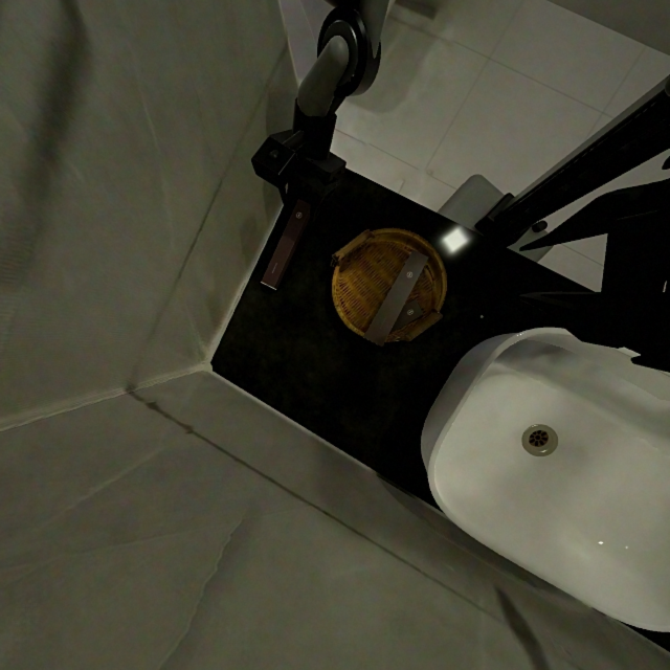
Is it more than 30cm from the camera to the long dark brown box located at (272,278)? Reply YES or NO.
=> YES
how far away is the surface at (602,152) from the camera in this shot
=> 47.9cm
Work out how far the surface at (262,262) is from the camera's viewpoint.
=> 44.9cm
which is deeper the surface at (352,262) or the surface at (438,495)
=> The surface at (352,262)
The surface at (637,201) is how far from the camera?
=> 11.3cm
